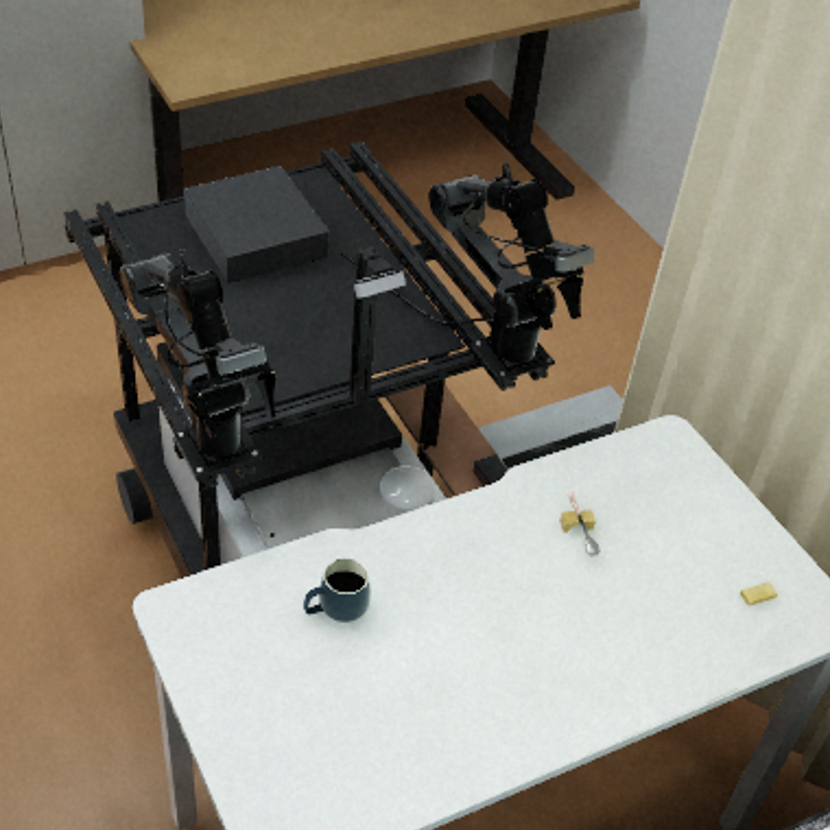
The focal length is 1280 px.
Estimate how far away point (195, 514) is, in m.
2.97
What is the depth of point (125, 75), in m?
3.71
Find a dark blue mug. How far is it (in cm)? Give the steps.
Position in the image: (337, 599)
Opposite edges: (337, 559), (337, 622)
Size in the image = 622 - 559 = 63 px
Physical size ≈ 10.9 cm
Distance = focal length * physical size / size in the image = 1280 * 10.9 / 63 = 221.5 cm
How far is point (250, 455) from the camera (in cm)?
226.4
